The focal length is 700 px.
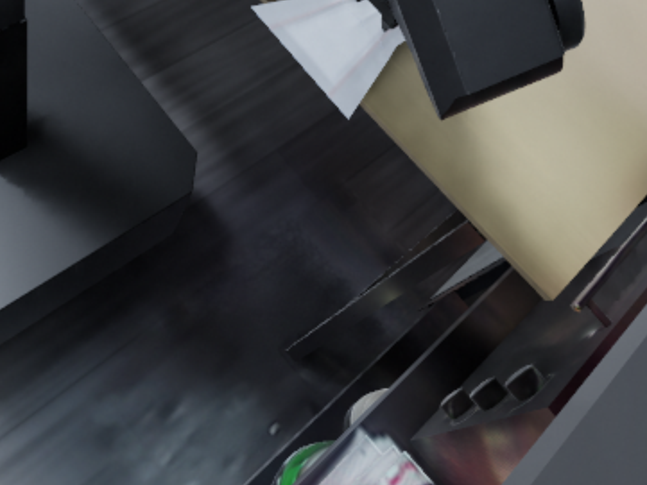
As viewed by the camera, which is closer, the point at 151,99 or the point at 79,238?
the point at 79,238

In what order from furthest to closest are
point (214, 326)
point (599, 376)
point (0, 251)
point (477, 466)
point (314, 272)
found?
point (314, 272) → point (214, 326) → point (0, 251) → point (477, 466) → point (599, 376)

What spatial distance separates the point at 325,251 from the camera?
1.63 meters

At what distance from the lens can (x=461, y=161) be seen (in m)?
0.90

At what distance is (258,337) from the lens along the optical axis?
1.49 metres

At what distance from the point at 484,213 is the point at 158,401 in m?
0.79

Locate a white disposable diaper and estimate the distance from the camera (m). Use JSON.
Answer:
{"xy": [328, 29], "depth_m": 0.889}

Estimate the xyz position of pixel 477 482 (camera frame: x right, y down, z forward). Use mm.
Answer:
(205, 324, 969)

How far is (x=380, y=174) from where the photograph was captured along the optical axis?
5.819ft

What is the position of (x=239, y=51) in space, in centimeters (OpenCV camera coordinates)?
(-21.6, -48.8, 175.4)

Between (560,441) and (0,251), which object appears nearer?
(560,441)

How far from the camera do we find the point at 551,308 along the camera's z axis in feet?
3.72

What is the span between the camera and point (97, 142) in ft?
4.11

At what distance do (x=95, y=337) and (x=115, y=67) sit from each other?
21.14 inches

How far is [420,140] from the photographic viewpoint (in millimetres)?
888

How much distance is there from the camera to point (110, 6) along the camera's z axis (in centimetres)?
165.9

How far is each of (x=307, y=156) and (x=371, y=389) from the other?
601 millimetres

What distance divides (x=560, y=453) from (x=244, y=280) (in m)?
1.09
